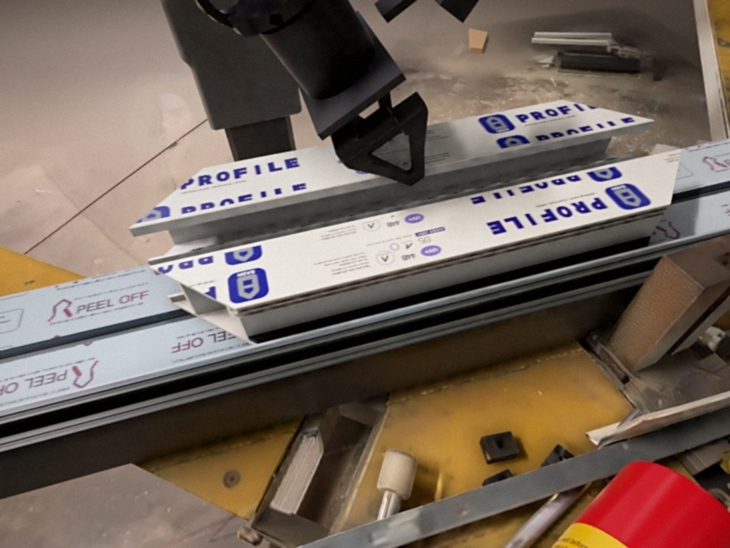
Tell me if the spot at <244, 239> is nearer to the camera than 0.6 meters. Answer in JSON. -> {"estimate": true}
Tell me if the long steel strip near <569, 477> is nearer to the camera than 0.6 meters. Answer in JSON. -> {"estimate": true}
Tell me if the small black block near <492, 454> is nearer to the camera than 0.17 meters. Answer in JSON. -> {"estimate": false}
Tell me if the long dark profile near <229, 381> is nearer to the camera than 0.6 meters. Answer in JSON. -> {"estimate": true}
